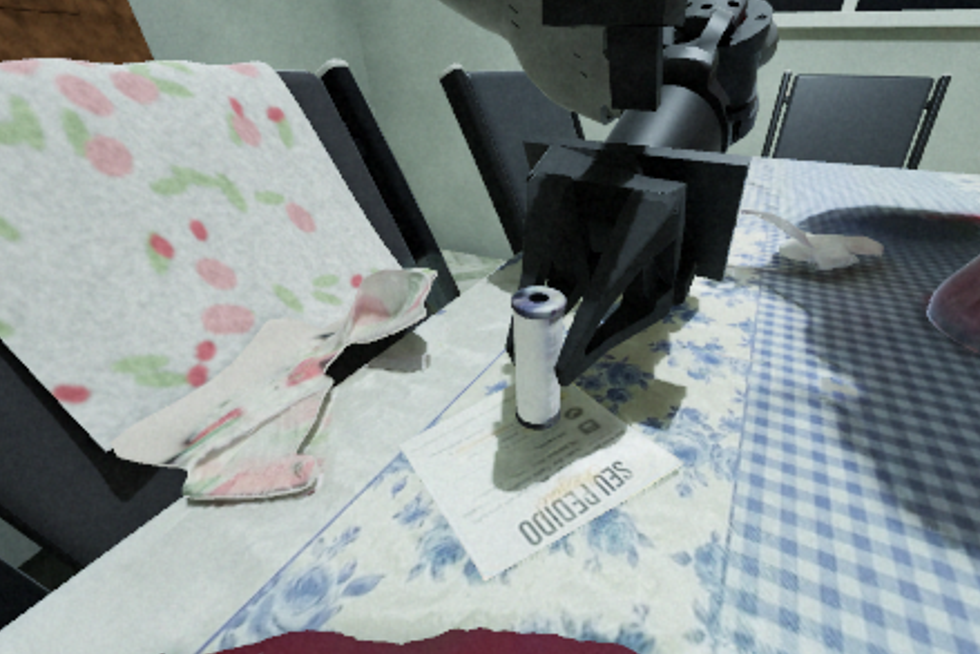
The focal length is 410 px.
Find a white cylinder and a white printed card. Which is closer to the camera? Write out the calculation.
White cylinder: at (536, 347), depth ≈ 15.6 cm
White printed card: at (501, 485), depth ≈ 18.7 cm
Depths: 15.6 < 18.7
Answer: white cylinder
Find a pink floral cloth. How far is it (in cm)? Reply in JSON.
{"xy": [83, 224], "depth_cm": 21.1}
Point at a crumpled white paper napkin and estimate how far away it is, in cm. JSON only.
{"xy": [824, 251], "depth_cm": 37.4}
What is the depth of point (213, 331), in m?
0.246
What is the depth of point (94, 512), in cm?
20.9
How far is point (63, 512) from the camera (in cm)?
20.0
